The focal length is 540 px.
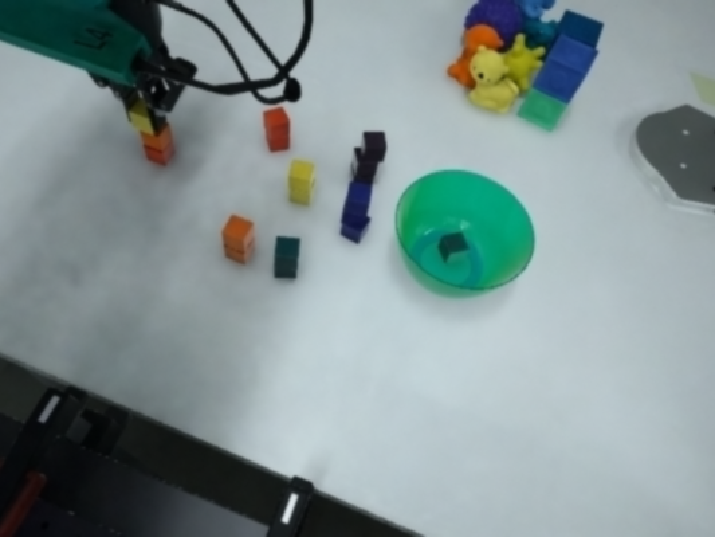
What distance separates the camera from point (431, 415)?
0.560 m

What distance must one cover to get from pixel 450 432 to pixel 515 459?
7.0cm

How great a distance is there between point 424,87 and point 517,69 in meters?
0.131

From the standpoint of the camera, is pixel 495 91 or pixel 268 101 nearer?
pixel 268 101

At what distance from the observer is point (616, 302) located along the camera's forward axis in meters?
0.655

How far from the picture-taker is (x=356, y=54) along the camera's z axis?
2.663 ft

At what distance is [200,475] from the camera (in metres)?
1.185

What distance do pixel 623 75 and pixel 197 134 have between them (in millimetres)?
659

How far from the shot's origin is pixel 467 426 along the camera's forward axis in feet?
1.834

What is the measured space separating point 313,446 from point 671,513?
1.182 ft

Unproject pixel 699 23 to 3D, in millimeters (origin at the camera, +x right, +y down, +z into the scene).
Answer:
(596, -427, 957)

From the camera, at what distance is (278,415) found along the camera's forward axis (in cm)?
54.0

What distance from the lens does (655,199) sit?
29.27 inches

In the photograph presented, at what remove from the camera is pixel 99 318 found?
565mm

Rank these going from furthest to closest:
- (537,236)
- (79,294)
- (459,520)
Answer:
(537,236) → (79,294) → (459,520)

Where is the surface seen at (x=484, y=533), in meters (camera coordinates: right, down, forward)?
(0.119, 0.248, 0.511)

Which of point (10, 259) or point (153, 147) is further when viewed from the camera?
point (153, 147)
